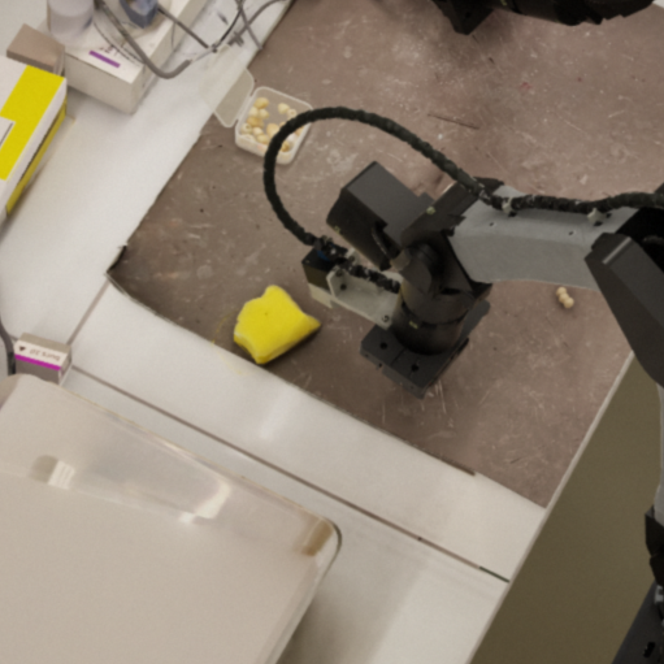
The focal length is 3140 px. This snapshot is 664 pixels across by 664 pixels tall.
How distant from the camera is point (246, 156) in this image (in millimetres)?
2723

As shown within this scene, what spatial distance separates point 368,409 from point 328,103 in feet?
1.003

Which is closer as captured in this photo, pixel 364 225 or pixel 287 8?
pixel 364 225

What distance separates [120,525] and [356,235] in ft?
0.968

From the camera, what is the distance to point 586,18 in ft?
8.853

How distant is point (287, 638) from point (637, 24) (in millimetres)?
723

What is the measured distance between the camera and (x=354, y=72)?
2.775 m

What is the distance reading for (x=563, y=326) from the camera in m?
2.663

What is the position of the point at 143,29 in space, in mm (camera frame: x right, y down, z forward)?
(-164, -263, 2727)

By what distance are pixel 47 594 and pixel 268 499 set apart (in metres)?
0.188

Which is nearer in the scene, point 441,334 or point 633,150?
point 441,334

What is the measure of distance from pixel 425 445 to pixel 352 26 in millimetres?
422

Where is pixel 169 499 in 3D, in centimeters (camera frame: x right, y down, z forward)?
(-12.5, 12.9, 241.4)

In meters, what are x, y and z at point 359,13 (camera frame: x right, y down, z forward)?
(0.024, -0.285, 2.807)

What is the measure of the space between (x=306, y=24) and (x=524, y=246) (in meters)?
0.569

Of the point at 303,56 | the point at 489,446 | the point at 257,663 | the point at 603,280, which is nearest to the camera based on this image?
the point at 603,280

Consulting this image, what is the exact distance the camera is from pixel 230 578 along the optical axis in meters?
2.385

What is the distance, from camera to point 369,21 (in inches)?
110.36

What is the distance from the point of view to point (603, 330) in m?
2.664

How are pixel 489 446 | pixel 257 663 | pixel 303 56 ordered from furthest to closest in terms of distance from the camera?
1. pixel 303 56
2. pixel 489 446
3. pixel 257 663

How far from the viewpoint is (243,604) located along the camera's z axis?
93.50 inches

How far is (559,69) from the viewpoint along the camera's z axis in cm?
279.2

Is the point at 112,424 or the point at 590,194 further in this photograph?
the point at 590,194
